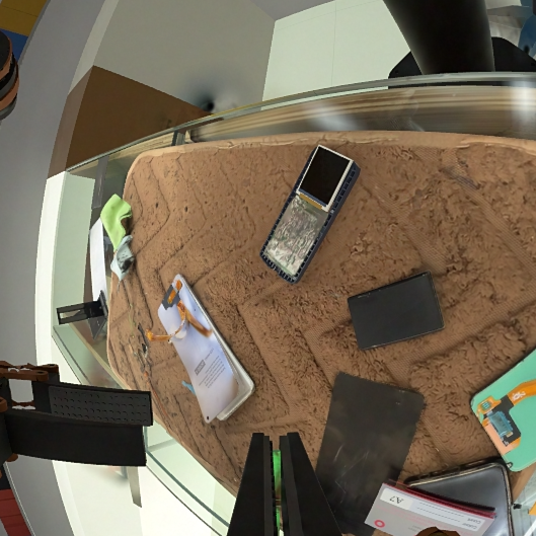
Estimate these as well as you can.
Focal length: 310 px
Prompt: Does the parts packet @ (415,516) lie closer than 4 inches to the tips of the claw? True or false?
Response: False.

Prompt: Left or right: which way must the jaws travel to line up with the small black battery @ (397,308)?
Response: Going by the photo, right.

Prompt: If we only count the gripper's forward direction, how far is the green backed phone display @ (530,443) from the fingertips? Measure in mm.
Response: That'd be 25 millimetres.

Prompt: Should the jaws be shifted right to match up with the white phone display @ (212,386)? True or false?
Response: False.

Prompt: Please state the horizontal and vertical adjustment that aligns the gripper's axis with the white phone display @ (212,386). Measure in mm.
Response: It's 58 millimetres left and 42 millimetres down in the gripper's frame.

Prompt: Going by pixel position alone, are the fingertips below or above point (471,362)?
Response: The fingertips appear below point (471,362) in the image.

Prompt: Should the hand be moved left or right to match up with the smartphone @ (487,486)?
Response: From what I can see, right.

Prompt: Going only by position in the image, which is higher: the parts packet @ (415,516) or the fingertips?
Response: In the image, the fingertips appear higher than the parts packet @ (415,516).

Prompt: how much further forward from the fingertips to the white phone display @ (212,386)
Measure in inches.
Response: About 8 inches.

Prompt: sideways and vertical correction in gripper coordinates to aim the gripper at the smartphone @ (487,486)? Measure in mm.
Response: To center the smartphone @ (487,486) on the tool axis, the gripper moves 151 millimetres right and 83 millimetres down.

